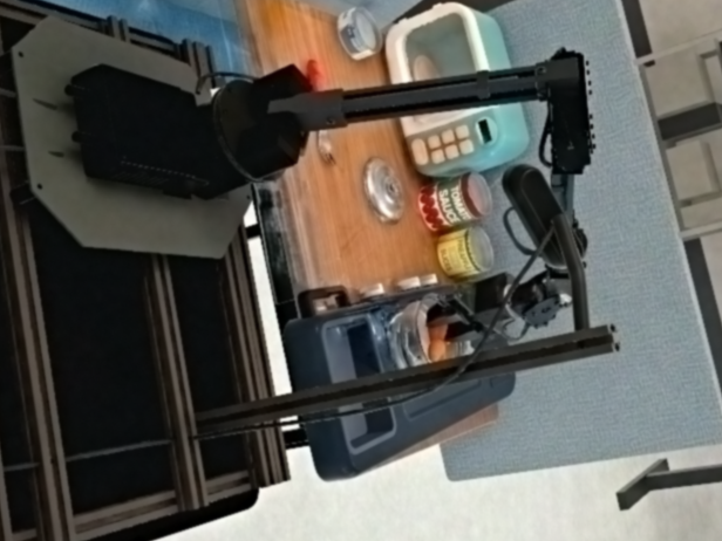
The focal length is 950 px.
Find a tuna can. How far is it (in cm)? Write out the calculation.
Position in the image: (355, 34)
Edge pixels: (348, 10), (369, 56)
Size in the image = sqrt((369 - 348)^2 + (56 - 10)^2) = 51 px
Actual size ≈ 6.5 cm
Depth = focal length * actual size / size in the image = 950 * 6.5 / 51 = 121.1 cm
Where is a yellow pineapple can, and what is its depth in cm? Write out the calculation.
Position in the image: (474, 246)
Edge pixels: (459, 230), (470, 275)
Size in the image = sqrt((470 - 459)^2 + (275 - 230)^2) = 46 px
Actual size ≈ 6.5 cm
Depth = focal length * actual size / size in the image = 950 * 6.5 / 46 = 134.2 cm
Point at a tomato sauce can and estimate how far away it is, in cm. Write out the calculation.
Position in the image: (455, 194)
Edge pixels: (420, 212), (489, 189)
Size in the image = sqrt((489 - 420)^2 + (212 - 189)^2) = 73 px
Actual size ≈ 10.6 cm
Depth = focal length * actual size / size in the image = 950 * 10.6 / 73 = 137.9 cm
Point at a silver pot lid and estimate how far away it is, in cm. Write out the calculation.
Position in the image: (380, 190)
Edge pixels: (372, 157), (394, 224)
Size in the image = sqrt((394 - 372)^2 + (224 - 157)^2) = 71 px
Actual size ≈ 9.4 cm
Depth = focal length * actual size / size in the image = 950 * 9.4 / 71 = 125.8 cm
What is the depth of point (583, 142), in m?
0.79
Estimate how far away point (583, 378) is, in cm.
134.6
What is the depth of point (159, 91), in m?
0.83
